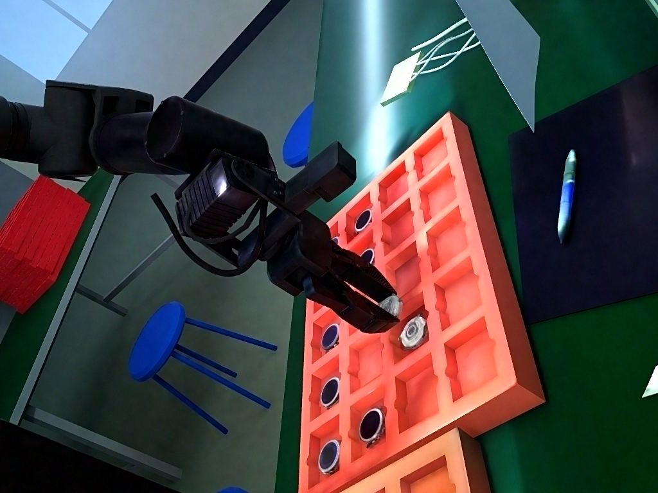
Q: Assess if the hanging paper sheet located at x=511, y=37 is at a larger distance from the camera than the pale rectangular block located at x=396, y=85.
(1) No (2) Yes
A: (1)
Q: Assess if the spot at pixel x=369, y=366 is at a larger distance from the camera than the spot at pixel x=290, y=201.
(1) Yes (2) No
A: (1)
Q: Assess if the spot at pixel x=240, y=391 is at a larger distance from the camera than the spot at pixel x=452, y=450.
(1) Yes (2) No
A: (1)
